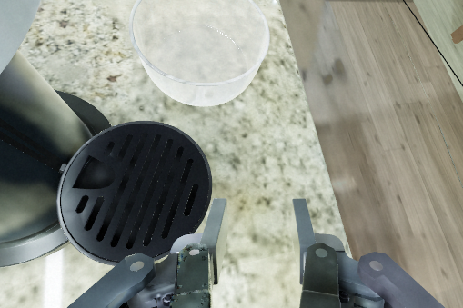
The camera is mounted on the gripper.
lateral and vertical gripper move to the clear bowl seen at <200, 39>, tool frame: Left: 6.9 cm; up: 8.8 cm
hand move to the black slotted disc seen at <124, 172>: Left: 8.5 cm; up: 1.1 cm; forward: 2.8 cm
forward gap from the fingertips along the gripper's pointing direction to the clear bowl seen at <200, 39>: 19.5 cm
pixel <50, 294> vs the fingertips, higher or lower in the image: Lower
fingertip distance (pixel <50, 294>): 17.7 cm
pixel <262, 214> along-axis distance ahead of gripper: 9.0 cm
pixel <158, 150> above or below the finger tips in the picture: Above
